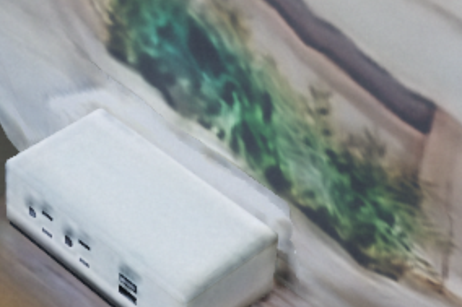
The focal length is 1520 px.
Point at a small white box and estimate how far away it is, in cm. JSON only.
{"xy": [197, 257], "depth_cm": 77.1}
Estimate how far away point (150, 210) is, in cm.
79.6
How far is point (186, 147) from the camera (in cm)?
84.4
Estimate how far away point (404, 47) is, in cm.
64.5
